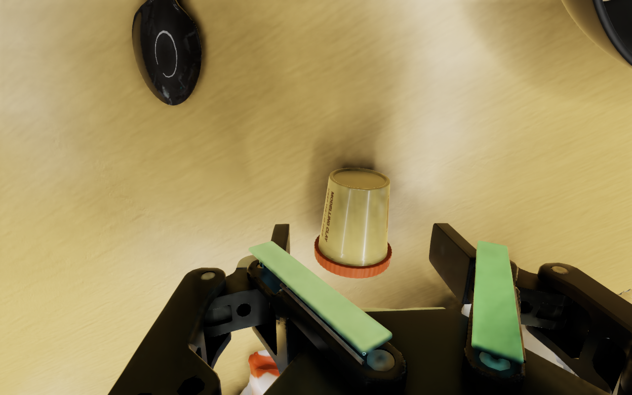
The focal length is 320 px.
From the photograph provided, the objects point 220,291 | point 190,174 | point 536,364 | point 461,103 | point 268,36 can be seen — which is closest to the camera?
point 536,364

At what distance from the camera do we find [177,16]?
15.7 cm

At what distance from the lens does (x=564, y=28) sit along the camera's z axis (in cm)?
16.9

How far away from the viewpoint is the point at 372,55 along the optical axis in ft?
0.574

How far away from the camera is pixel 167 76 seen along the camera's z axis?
0.169 meters

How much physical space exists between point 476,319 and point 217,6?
0.173 metres

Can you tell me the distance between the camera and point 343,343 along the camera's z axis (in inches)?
2.90

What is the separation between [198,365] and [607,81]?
245 mm

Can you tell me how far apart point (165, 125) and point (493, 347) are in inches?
7.62

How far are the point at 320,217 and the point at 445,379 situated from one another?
0.163 metres

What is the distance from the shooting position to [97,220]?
23.1cm

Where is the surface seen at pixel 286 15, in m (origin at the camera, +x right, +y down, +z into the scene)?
(-0.015, -0.092, 0.164)

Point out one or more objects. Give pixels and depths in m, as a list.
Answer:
- black spoon (169, 24): 0.157 m
- yellow container (355, 194): 0.179 m

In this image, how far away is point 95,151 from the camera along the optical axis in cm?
20.2

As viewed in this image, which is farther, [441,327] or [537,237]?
[537,237]

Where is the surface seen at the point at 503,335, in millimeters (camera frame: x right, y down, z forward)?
(42, 31, 73)

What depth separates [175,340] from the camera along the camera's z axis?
0.269ft

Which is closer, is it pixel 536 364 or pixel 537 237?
pixel 536 364
